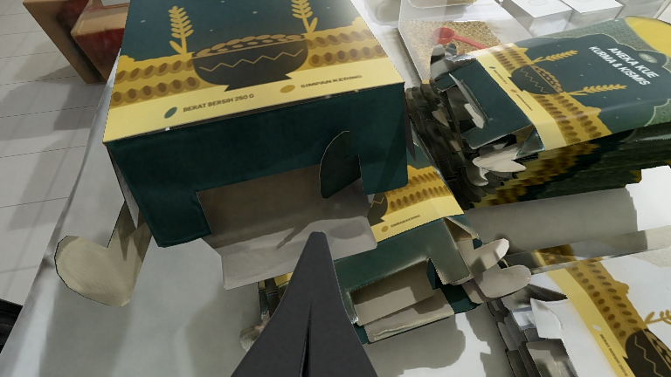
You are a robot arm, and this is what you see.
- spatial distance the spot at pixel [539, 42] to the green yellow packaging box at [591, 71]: 6.7 cm
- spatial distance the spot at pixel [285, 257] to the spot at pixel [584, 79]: 29.9 cm
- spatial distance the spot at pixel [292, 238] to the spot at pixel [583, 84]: 28.5 cm
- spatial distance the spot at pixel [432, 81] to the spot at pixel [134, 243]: 36.1 cm
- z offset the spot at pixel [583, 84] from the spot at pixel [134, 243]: 14.1 cm
